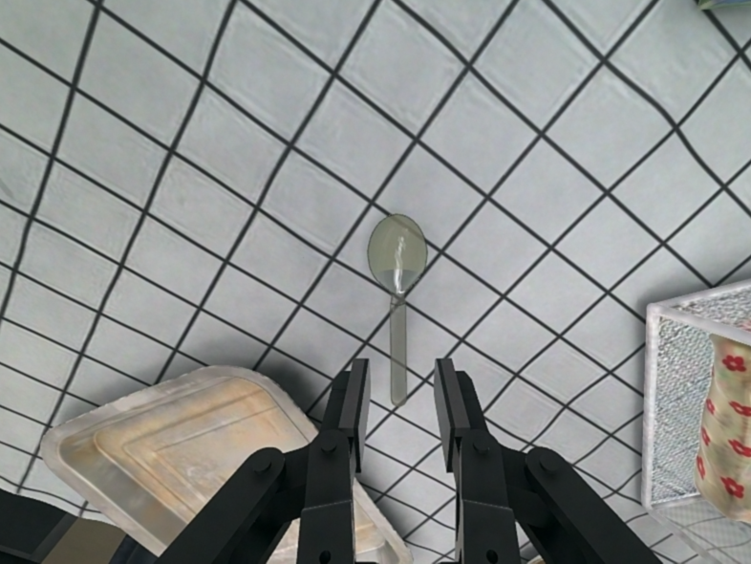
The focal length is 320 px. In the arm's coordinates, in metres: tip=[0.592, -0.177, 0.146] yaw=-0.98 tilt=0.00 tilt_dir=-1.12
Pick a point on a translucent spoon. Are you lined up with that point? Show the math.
Translucent spoon: at (399, 249)
Where the gripper would land: (400, 318)
Gap right in the picture ≈ -0.001 m
Gap up in the picture ≈ 0.040 m
Picture right, in the arm's axes = (cos(yaw), sin(yaw)) = (cos(-0.98), sin(-0.98)) = (0.557, -0.830)
Picture up, in the arm's axes = (-sin(yaw), cos(yaw)) = (0.830, 0.557)
Move = gap right * picture right + gap up * picture up = -0.001 * (0.557, -0.830) + 0.040 * (0.830, 0.557) = (0.033, 0.023) m
Goal = tip + move = (0.592, -0.177) + (0.033, 0.023) = (0.625, -0.154) m
Distance to move = sqrt(0.033^2 + 0.023^2) = 0.040 m
Lined up (within 0.02 m)? 0.040 >= 0.02, so no
